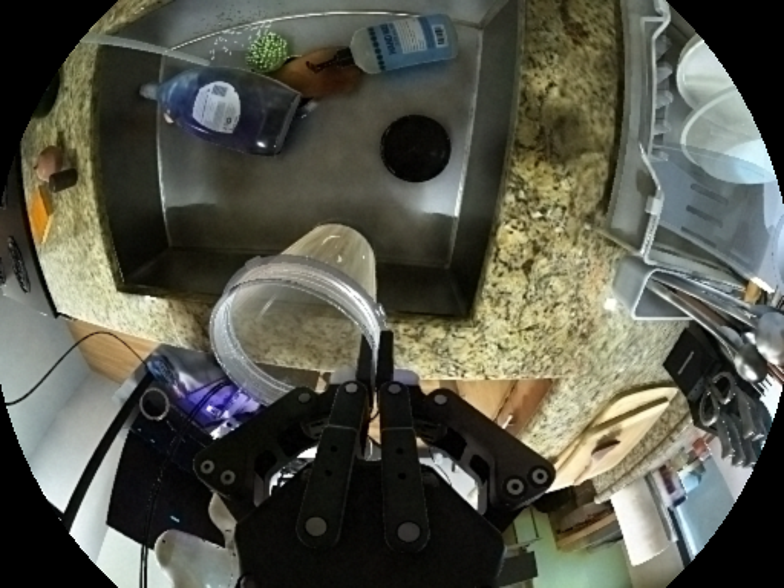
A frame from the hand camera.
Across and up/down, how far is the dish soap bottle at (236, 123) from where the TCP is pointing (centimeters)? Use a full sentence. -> The in-plane displacement between the gripper axis and the dish soap bottle at (236, 123) amounts to 19.3 cm to the left and 15.7 cm up.
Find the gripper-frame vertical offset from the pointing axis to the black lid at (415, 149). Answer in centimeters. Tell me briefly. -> It's 10.2 cm up in the gripper's frame.
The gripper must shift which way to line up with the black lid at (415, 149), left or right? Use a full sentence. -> Compared with the jaws, the black lid at (415, 149) is off to the right.
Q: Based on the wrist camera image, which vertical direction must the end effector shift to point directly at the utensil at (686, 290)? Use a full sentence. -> Seen from the hand camera, aiming at the utensil at (686, 290) calls for a shift up.
